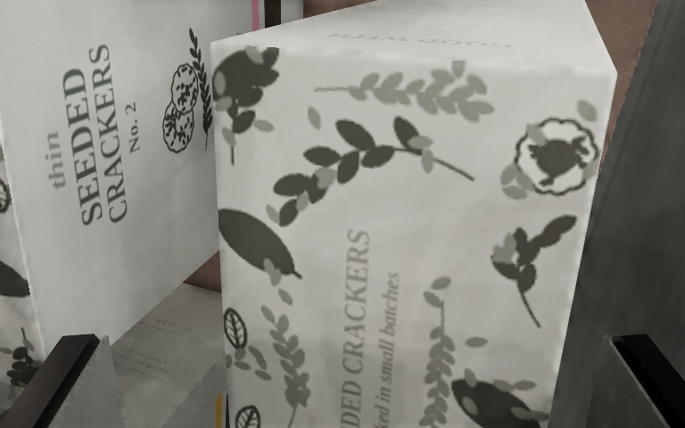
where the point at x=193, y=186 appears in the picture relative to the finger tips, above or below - Above.
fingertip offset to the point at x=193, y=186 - Left by 2.1 inches, up by 0.2 inches, forward by 3.4 inches.
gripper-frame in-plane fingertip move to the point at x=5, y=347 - Left by 3.4 inches, down by 0.5 inches.
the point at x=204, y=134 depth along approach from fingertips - 3.8 inches.
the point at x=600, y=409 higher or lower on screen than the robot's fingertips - Lower.
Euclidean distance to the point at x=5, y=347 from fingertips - 3.5 inches.
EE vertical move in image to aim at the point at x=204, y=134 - Up.
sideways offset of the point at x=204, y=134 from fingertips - Left by 1.9 inches.
